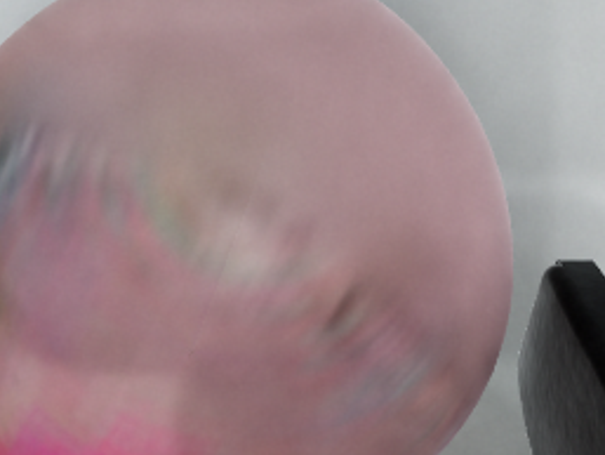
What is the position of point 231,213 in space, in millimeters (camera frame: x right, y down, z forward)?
(-7, -1, 94)

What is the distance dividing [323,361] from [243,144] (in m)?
0.02

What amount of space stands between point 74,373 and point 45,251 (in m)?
0.01

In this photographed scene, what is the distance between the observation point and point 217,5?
10.0 centimetres

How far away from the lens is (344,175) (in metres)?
0.10

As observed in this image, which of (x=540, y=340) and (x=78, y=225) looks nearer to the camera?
(x=78, y=225)

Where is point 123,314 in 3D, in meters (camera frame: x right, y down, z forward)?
(-0.017, 0.008, 0.095)

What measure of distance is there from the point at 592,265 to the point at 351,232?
1.57 inches

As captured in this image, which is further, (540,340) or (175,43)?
(540,340)

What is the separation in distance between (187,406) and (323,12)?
1.67 inches

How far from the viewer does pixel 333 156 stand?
9.7cm

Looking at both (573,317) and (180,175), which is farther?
(573,317)

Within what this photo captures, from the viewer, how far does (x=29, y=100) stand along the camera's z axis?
0.325 feet

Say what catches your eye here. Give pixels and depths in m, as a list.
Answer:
- pink round food (165, 310): 0.095 m

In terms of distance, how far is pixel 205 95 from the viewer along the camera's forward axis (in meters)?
0.10

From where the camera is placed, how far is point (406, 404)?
0.11 metres

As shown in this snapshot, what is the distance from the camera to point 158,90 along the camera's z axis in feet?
0.31

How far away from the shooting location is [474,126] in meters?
0.11
